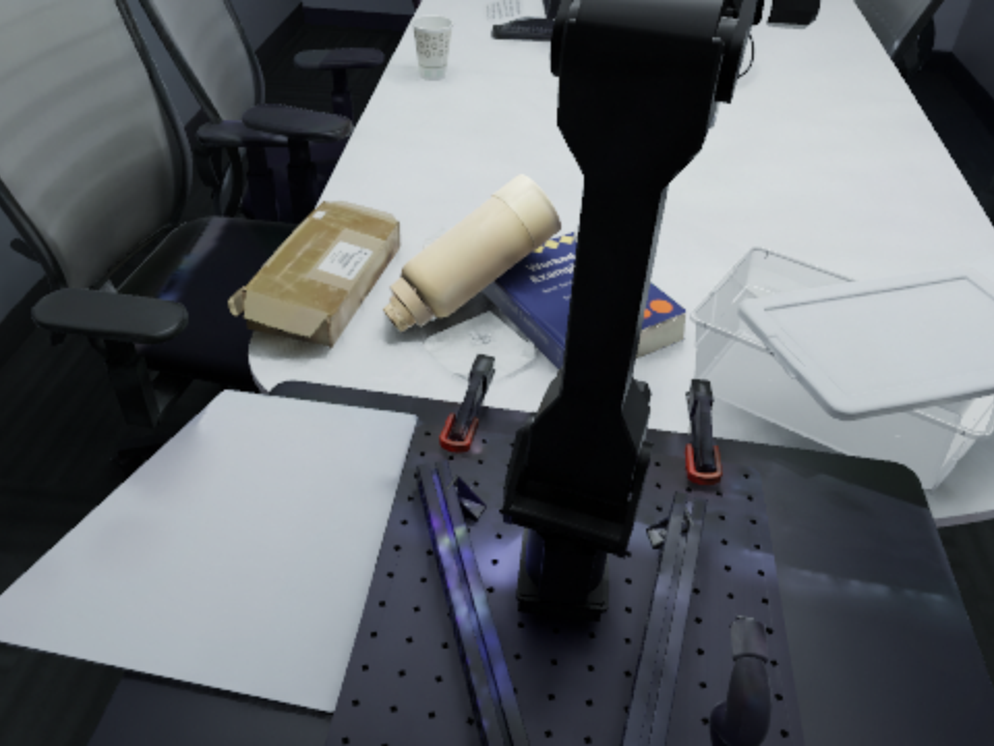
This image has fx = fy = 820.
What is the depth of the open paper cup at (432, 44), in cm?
174.1
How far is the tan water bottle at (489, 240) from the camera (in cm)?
106.0
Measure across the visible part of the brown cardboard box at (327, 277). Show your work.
True size ≈ 14.6 cm
Edges: (285, 239), (360, 308)
Size in the image = √((360 - 285)² + (308 - 239)²) = 102 px
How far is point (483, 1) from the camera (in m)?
2.21
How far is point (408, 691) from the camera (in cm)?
54.8
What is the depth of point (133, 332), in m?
1.22
